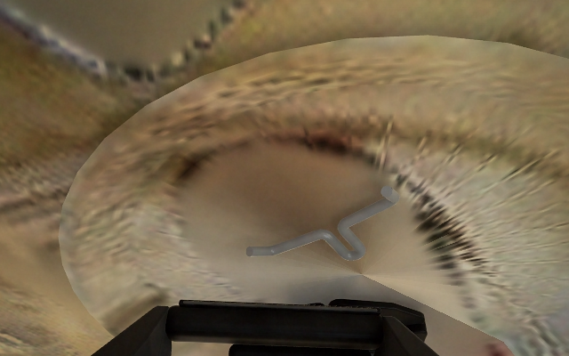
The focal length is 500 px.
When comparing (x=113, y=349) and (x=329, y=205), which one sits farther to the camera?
(x=329, y=205)

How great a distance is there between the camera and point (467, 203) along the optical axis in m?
0.107

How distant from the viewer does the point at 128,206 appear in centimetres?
10.9

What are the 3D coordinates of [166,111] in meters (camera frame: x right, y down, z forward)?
(-0.019, -0.011, 0.081)

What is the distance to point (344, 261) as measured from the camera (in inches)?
4.86

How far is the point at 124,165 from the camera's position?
0.308 feet

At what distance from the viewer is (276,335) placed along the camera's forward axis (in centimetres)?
10.6

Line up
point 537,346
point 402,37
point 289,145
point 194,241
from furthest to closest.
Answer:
point 537,346 > point 194,241 > point 289,145 > point 402,37

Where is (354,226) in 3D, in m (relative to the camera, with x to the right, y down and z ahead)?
(0.016, 0.011, 0.113)

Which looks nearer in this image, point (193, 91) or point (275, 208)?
point (193, 91)

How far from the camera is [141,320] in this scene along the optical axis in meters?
0.098

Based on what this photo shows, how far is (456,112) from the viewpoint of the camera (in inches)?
3.51

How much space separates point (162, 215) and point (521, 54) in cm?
7.8

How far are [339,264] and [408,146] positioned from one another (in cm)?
4.2

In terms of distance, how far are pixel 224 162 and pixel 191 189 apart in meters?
0.011

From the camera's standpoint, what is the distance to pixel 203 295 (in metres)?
0.137

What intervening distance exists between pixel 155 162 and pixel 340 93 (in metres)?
0.039

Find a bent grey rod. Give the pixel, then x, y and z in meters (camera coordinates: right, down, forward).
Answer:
(387, 204), at (0.021, 0.005, 0.102)
